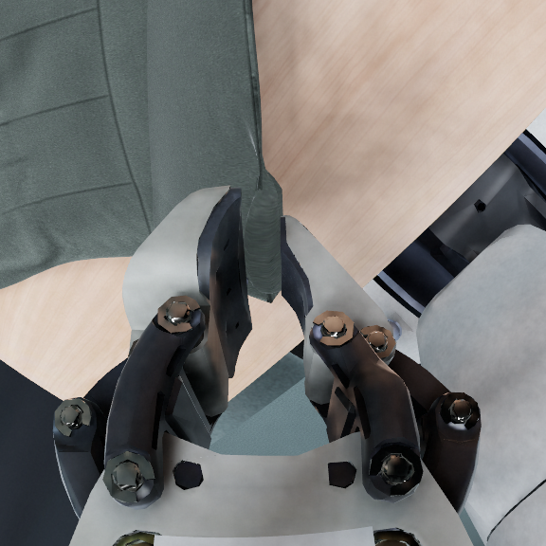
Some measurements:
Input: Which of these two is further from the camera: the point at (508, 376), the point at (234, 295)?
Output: The point at (508, 376).
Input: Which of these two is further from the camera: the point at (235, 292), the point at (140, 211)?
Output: The point at (140, 211).
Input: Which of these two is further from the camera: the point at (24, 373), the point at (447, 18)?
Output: The point at (24, 373).
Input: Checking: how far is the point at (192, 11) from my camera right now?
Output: 12.6 cm.
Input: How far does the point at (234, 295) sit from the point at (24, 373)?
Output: 34.6 cm.
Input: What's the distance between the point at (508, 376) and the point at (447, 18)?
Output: 20.7 cm.
